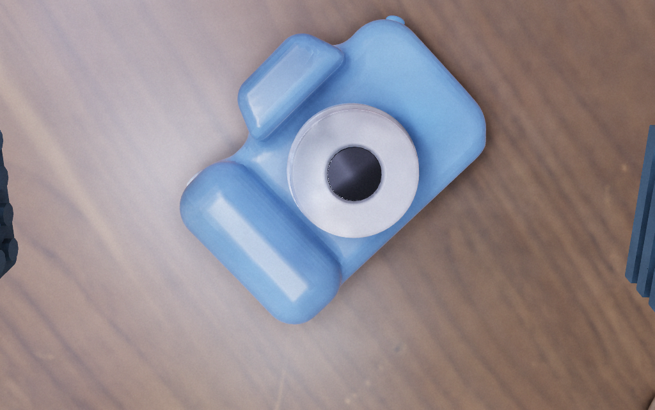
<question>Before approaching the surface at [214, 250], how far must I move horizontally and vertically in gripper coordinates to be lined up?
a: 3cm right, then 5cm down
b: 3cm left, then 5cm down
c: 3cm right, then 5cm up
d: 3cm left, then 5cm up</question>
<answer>b</answer>
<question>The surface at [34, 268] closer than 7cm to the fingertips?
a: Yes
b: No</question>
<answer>b</answer>
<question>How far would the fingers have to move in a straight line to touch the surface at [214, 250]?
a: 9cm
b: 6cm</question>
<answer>a</answer>
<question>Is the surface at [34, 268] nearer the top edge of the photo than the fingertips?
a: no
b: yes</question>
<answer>a</answer>
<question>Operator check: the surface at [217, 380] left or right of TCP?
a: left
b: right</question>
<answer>a</answer>
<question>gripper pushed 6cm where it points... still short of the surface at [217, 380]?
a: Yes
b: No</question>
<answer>a</answer>
